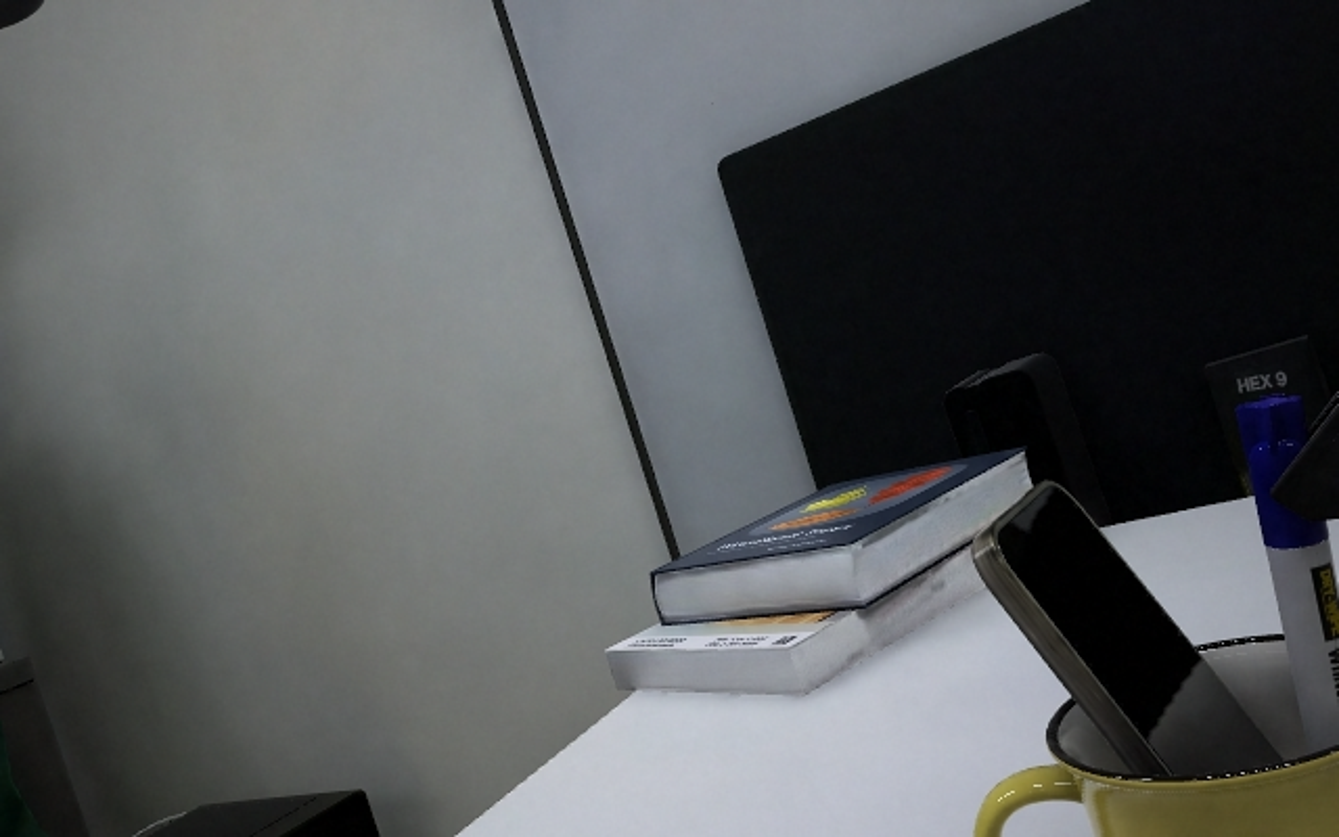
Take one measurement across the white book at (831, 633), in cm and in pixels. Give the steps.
Real size ≈ 26.3 cm
Edge pixels: (617, 688), (964, 599)
Size in pixels = √((964 − 617)² + (688 − 599)²) = 358 px
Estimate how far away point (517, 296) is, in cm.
164.5
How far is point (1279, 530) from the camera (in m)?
0.31
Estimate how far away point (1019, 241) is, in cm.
126.2
